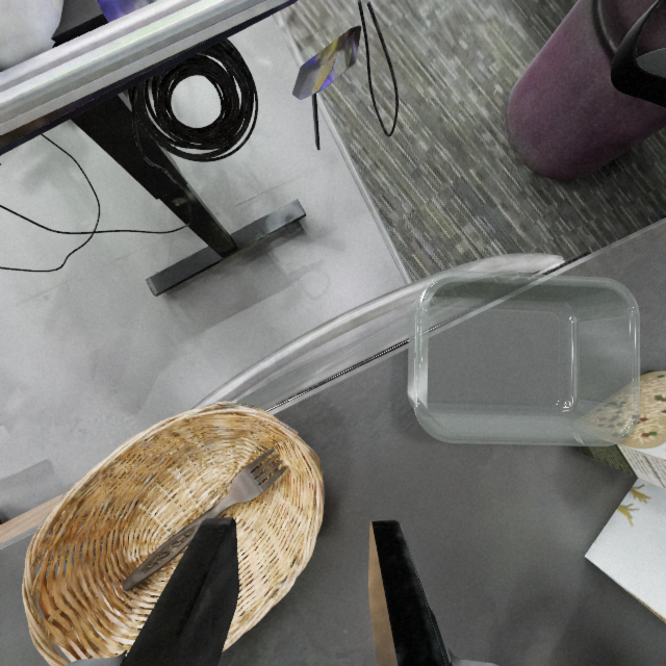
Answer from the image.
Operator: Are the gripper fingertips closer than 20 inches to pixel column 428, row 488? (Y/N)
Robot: Y
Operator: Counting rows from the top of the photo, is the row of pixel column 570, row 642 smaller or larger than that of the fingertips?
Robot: larger
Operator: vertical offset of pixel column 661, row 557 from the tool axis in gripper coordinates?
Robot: 5.8 inches down
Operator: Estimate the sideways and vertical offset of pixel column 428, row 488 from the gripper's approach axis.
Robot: 3.7 inches right; 4.7 inches down
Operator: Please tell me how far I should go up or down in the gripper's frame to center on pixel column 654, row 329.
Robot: 1.0 inches up
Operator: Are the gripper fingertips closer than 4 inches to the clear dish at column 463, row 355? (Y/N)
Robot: N
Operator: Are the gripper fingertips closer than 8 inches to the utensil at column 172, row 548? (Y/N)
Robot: N
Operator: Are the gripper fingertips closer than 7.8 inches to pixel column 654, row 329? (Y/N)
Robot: N
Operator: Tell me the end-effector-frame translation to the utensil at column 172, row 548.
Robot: 4.9 inches left; 5.8 inches down; 6.7 inches forward
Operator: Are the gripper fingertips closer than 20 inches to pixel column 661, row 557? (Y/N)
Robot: Y
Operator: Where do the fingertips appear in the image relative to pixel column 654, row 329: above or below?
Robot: below
